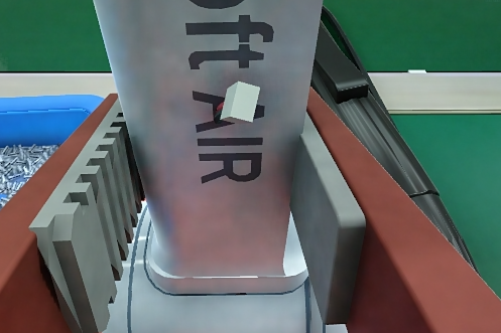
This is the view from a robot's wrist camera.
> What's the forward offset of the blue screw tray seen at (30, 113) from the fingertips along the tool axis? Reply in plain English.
The fingertips would draw even with the blue screw tray seen at (30, 113) after a forward move of 10.8 cm.
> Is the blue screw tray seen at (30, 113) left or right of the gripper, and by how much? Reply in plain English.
Measured sideways from the fingers, the position of the blue screw tray seen at (30, 113) is 10.1 cm left.
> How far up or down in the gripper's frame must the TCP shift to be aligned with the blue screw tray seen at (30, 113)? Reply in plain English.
The up/down move of the end effector in its own frame that lines it up with the blue screw tray seen at (30, 113) is 4.2 cm down.
